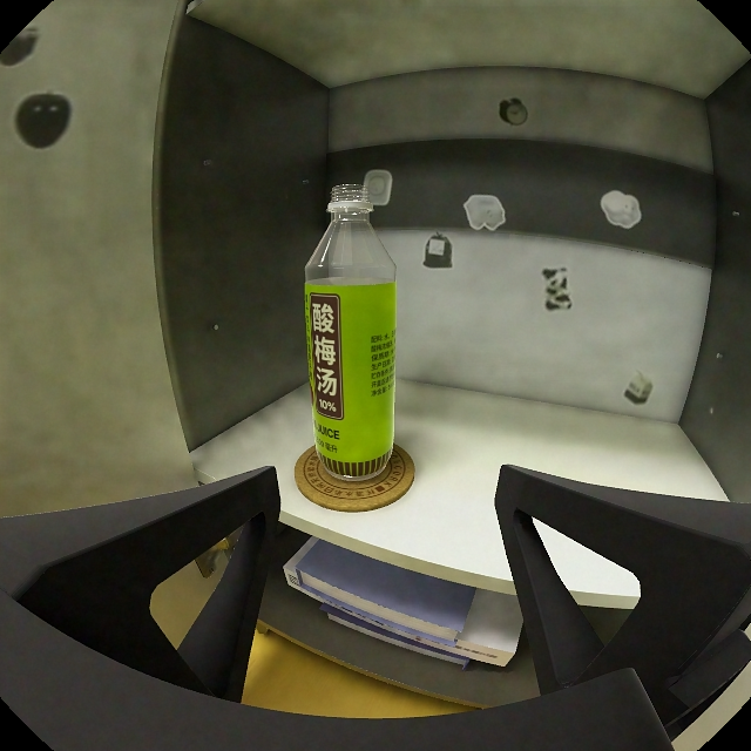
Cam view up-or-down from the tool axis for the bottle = up
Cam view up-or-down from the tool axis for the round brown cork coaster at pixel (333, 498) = down
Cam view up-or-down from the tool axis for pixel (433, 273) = up
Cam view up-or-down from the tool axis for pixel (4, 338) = up
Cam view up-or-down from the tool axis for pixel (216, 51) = up
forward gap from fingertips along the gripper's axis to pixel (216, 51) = 19.4 centimeters
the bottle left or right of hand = left
